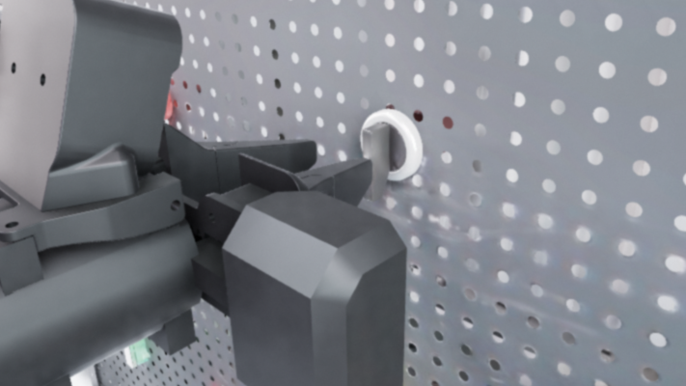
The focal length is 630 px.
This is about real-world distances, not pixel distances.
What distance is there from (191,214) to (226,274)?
1.48 inches

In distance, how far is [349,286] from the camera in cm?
14.1

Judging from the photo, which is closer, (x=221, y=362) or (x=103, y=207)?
(x=103, y=207)

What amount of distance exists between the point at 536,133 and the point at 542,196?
2.6 centimetres

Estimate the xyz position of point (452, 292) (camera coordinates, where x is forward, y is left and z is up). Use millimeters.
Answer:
(301, -52, -48)

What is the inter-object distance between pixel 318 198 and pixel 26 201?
0.259 feet

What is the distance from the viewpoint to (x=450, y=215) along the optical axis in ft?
0.941

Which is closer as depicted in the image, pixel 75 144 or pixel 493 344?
pixel 75 144

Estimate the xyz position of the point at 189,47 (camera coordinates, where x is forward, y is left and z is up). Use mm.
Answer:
(391, 97, 92)

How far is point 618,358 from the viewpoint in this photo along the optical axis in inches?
9.82

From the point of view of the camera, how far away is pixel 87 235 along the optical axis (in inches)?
6.37

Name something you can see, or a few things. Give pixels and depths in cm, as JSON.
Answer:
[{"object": "rotary switch", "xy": [375, 137], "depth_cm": 28.1}]

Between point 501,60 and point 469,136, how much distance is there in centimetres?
3.6

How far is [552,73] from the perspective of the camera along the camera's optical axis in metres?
0.230

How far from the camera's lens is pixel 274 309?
0.152 metres

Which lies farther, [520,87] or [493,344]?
[493,344]

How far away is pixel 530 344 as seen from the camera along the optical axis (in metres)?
0.278

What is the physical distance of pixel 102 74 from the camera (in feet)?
0.510
